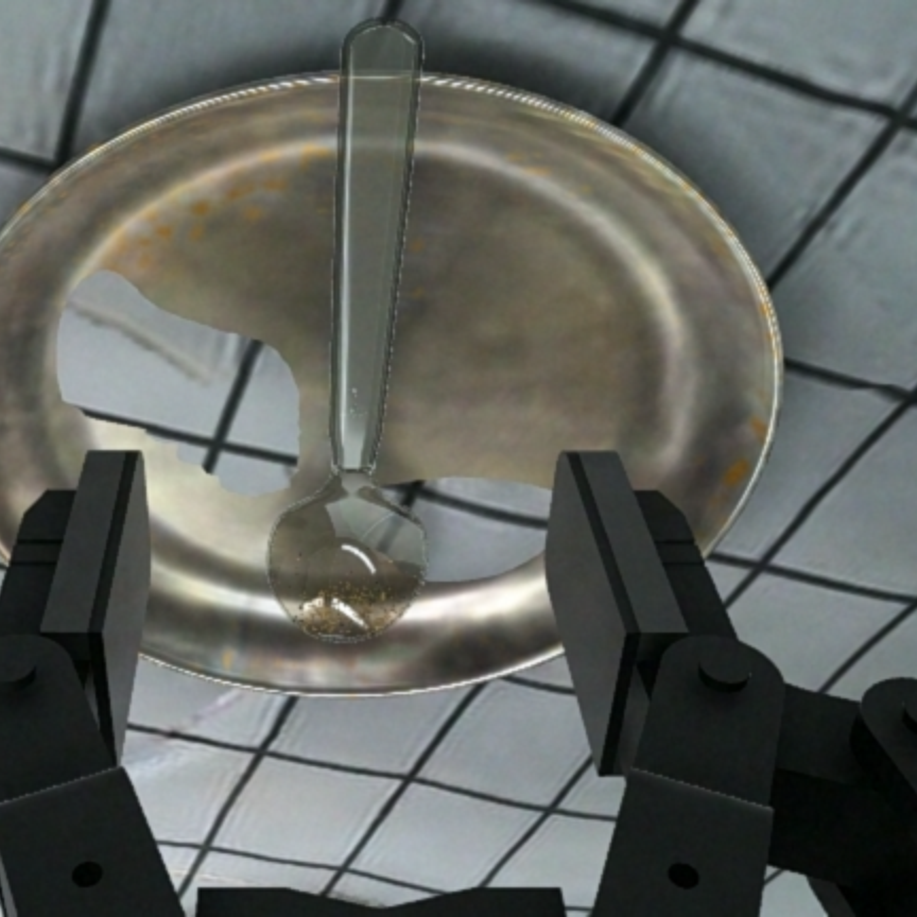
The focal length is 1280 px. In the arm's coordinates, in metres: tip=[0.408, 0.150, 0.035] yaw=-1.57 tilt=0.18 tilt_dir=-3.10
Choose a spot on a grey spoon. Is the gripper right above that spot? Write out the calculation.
Grey spoon: at (330, 559)
Where the gripper would land: (339, 327)
Error right in the picture ≈ 0.000 m
Error up in the picture ≈ -0.067 m
Picture right, in the arm's axes = (cos(yaw), sin(yaw)) = (cos(-1.57), sin(-1.57)) = (0.001, -1.000)
Picture up, in the arm's axes = (-sin(yaw), cos(yaw)) = (1.000, 0.001)
Move = error right * picture right + error up * picture up = 0.000 * (0.001, -1.000) + (-0.067) * (1.000, 0.001) = (-0.067, 0.000) m
New position = tip + move = (0.408, 0.150) + (-0.067, 0.000) = (0.341, 0.150) m
Length of the move = sqrt((-0.067)^2 + 0.000^2) = 0.067 m
Lined up (within 0.02 m)? 0.067 >= 0.02, so no
